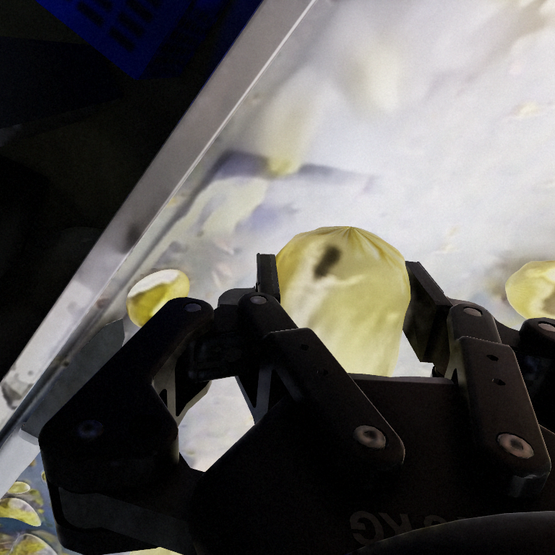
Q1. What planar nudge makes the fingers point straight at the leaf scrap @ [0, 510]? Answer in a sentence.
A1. In the plane at right angles to the fingers, the tool must move to align with the leaf scrap @ [0, 510] by 253 mm to the left and 273 mm down.

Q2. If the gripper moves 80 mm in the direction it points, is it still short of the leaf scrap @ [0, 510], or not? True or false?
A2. true

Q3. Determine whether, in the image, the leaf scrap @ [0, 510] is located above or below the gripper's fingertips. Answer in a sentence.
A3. In the image, the leaf scrap @ [0, 510] is below the gripper's fingertips.

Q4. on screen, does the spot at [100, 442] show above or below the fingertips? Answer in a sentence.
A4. The spot at [100, 442] appears below the fingertips in the frame.

